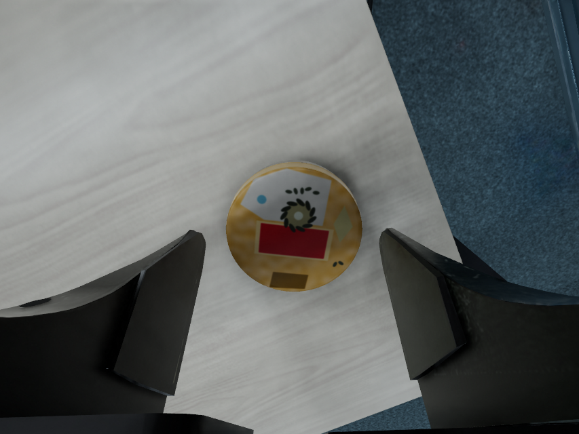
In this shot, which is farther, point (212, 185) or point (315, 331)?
point (315, 331)

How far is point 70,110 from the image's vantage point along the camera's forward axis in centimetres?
15.8

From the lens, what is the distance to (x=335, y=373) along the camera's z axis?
22.0 centimetres

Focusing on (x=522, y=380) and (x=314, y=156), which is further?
(x=314, y=156)

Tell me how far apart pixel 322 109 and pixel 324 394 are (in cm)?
19.9

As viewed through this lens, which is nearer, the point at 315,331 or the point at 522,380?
the point at 522,380

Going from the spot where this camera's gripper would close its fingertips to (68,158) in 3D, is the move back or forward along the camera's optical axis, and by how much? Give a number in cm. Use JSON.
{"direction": "forward", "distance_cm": 2.2}

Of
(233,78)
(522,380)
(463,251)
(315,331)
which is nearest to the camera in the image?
(522,380)

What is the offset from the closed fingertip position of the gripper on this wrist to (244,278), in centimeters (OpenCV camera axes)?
(-2.8, 3.3, 4.7)

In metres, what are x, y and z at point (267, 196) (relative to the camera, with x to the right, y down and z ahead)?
(-0.010, -0.010, 0.148)

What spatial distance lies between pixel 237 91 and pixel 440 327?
0.134 meters

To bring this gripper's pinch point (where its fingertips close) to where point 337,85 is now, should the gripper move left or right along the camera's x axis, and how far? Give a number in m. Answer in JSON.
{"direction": "right", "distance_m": 0.023}

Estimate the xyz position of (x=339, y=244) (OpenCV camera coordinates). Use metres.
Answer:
(0.026, 0.014, 0.157)

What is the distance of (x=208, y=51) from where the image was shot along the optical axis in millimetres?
148

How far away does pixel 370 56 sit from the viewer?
0.482 feet

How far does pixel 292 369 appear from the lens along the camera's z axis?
21.9cm

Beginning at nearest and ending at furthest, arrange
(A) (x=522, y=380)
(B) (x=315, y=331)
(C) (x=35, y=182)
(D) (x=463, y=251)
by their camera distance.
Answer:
(A) (x=522, y=380)
(C) (x=35, y=182)
(B) (x=315, y=331)
(D) (x=463, y=251)

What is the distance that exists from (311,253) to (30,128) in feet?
0.509

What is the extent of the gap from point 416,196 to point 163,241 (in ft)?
0.485

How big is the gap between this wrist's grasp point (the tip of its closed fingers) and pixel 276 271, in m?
0.031

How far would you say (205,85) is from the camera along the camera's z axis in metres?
0.153

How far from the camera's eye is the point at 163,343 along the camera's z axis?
10.9 cm

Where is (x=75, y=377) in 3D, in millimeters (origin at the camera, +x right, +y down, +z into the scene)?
(-48, 36, 71)

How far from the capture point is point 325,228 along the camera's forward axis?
0.154m

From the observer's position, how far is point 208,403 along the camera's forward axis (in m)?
0.231

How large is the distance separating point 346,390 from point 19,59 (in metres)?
0.273

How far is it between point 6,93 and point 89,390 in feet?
0.515
